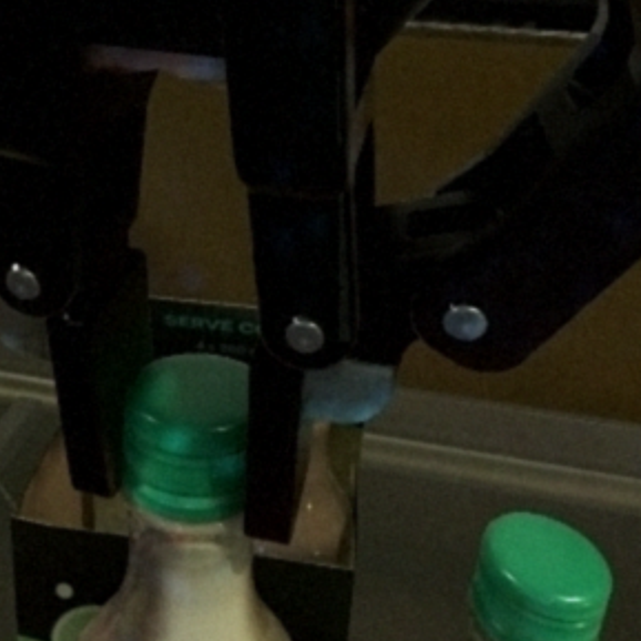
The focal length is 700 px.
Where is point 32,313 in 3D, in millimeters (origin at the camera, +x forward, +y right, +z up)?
(91, -39, 1)

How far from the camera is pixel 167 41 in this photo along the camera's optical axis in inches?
2.71

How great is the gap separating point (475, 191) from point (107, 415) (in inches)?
2.53

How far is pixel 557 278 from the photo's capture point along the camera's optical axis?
0.076 m

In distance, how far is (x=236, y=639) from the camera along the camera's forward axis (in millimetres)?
129

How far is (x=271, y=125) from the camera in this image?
0.065 metres

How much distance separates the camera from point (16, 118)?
0.069 meters

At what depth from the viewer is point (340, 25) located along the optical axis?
0.060m

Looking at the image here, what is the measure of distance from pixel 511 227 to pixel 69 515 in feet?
0.839

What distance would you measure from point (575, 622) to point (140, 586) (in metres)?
0.086

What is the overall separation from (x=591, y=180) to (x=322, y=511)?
184 mm

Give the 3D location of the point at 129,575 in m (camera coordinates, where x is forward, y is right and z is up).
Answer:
(0.127, -0.034, -0.044)

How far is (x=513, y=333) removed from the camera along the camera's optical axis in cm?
8.1

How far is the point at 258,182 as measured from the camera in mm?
70

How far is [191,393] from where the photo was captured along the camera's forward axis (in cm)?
11.4

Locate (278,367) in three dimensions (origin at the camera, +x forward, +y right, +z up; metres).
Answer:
(0.093, -0.006, -0.006)
